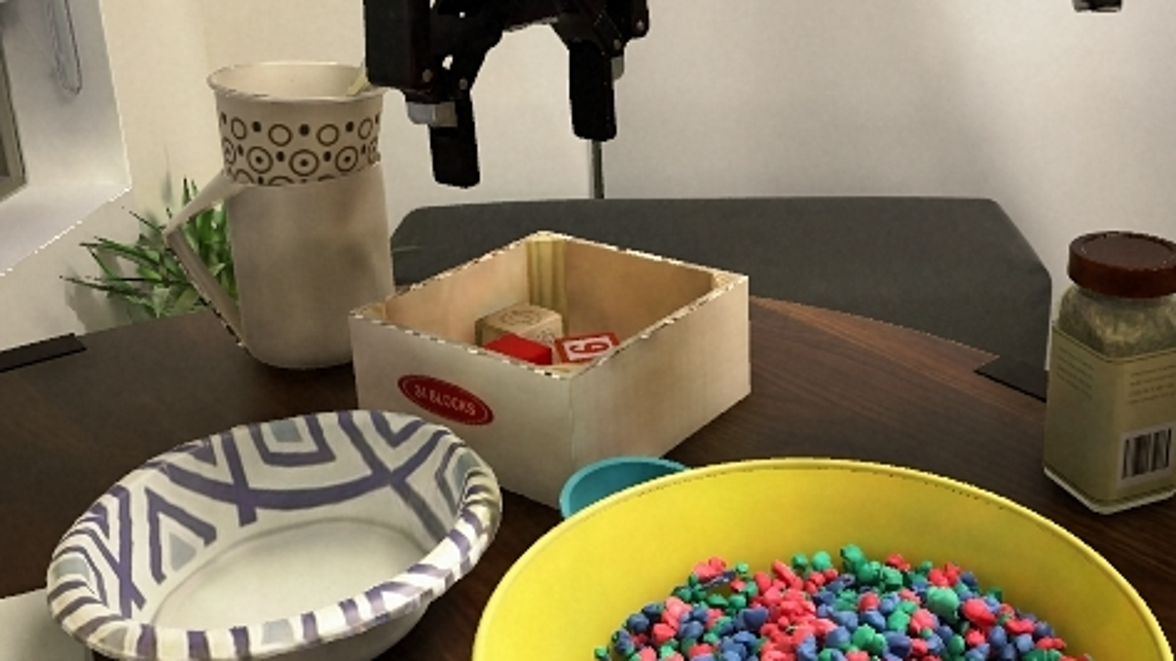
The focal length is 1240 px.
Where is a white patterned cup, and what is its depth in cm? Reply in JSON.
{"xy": [321, 132], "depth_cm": 60.5}
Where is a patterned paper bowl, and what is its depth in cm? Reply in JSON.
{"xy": [207, 592], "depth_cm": 46.1}
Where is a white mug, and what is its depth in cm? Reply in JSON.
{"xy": [279, 229], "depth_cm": 61.3}
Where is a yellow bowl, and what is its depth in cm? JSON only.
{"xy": [911, 513], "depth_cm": 39.1}
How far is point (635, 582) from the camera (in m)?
0.378
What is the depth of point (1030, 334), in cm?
163.3
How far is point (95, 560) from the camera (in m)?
0.426
